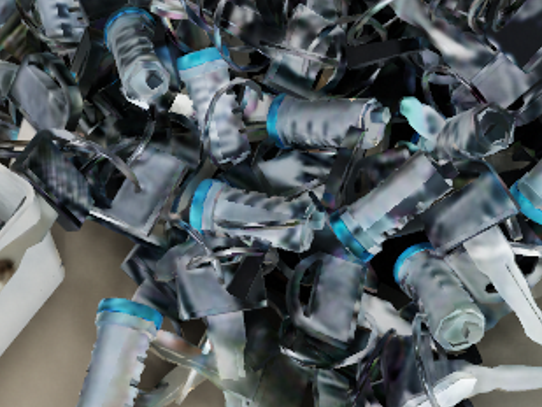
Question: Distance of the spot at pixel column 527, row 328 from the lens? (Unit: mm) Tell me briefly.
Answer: I'd say 186 millimeters.

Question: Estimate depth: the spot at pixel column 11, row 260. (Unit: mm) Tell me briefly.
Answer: Maybe 162 millimeters.

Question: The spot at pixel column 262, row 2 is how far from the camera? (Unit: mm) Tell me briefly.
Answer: Roughly 193 millimeters from the viewpoint.

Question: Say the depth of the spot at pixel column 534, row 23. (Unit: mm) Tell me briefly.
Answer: The camera is 183 millimeters from the spot at pixel column 534, row 23.

